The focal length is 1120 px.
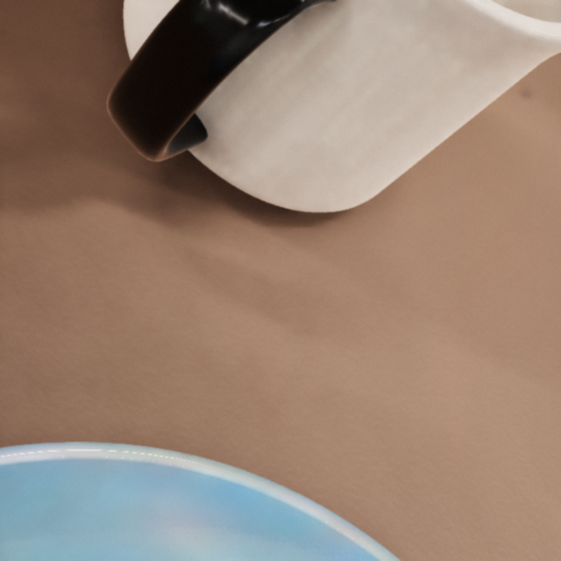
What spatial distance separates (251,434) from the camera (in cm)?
25.2

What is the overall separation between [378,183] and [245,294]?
0.045m

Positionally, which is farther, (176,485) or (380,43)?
(380,43)

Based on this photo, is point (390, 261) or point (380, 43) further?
point (390, 261)

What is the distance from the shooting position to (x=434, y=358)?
298 mm

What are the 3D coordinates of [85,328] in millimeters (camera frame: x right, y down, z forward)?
(-42, 10, 240)

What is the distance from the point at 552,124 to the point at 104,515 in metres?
0.249

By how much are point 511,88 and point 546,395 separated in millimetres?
117

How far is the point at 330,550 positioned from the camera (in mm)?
208

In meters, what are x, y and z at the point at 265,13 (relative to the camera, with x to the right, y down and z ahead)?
(-0.003, -0.049, 0.207)

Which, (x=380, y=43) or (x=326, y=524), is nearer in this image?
(x=326, y=524)

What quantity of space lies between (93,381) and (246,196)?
2.88 inches

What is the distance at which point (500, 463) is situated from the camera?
29.4 centimetres

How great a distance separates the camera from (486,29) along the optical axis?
0.733 feet

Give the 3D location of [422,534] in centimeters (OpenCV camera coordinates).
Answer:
(3.4, 6.0, 26.7)

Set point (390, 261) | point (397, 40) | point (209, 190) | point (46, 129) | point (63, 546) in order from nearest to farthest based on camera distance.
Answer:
point (63, 546) → point (397, 40) → point (46, 129) → point (209, 190) → point (390, 261)

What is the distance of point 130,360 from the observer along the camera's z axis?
0.242 m

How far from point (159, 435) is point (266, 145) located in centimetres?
7.2

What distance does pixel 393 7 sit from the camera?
8.83 inches

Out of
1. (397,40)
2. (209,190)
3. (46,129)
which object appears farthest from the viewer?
(209,190)

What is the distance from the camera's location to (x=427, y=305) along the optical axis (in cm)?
30.6

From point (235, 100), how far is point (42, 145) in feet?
0.148

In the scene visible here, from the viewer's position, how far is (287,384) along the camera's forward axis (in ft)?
0.867
